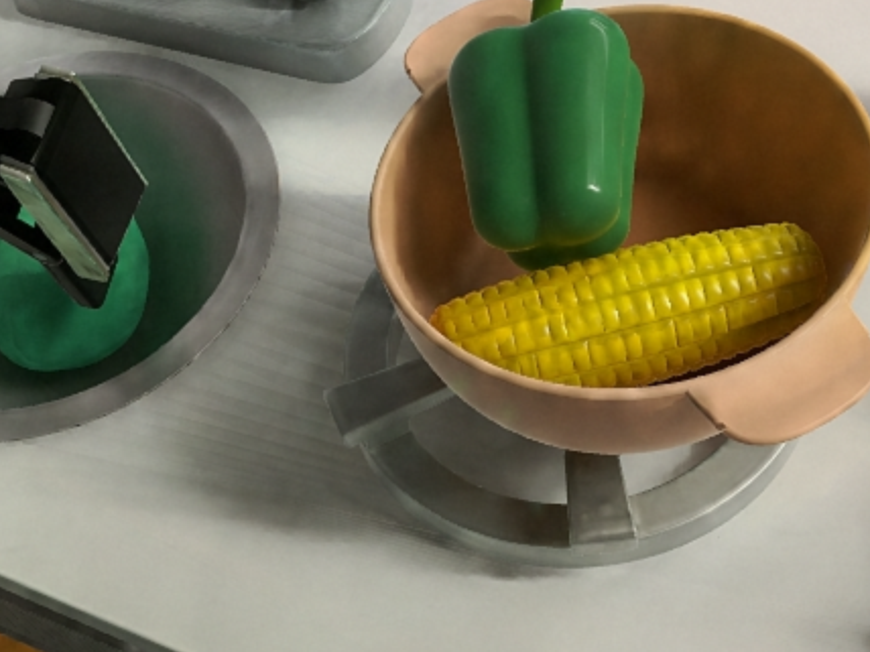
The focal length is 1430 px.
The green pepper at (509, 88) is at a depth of 13.5 in.
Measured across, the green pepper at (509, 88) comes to 1.9 in.
